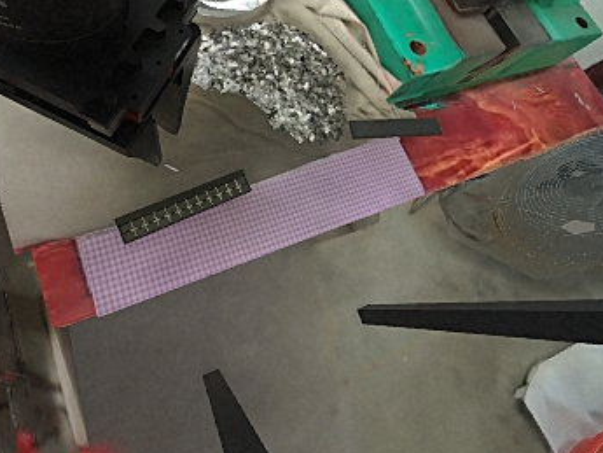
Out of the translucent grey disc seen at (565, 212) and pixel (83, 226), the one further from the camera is the translucent grey disc seen at (565, 212).
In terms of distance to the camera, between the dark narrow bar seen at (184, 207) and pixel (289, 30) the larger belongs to pixel (289, 30).
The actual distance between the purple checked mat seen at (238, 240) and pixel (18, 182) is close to 5.9 in.
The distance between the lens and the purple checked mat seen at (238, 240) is 9.2 in.
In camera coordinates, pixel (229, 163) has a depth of 9.6 in.
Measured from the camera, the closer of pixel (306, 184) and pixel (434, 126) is pixel (306, 184).
